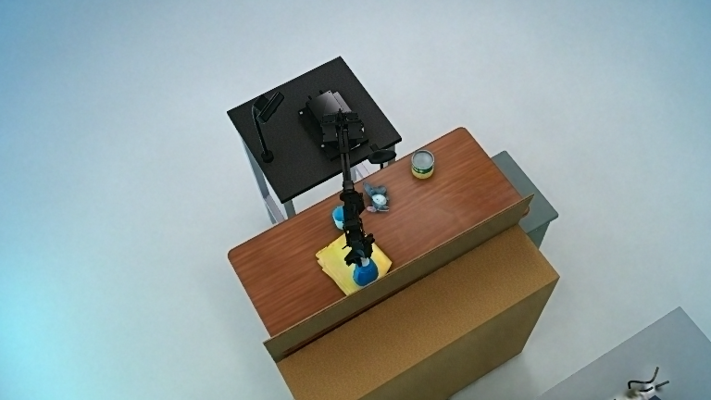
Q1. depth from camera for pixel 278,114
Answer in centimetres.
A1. About 223 centimeters

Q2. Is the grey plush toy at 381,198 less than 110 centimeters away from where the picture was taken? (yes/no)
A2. No

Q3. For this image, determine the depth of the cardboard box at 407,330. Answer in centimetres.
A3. About 189 centimeters

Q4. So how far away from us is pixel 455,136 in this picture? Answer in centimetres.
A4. About 215 centimeters

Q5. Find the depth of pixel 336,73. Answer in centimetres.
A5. About 229 centimeters

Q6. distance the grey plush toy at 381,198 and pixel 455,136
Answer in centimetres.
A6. About 32 centimeters

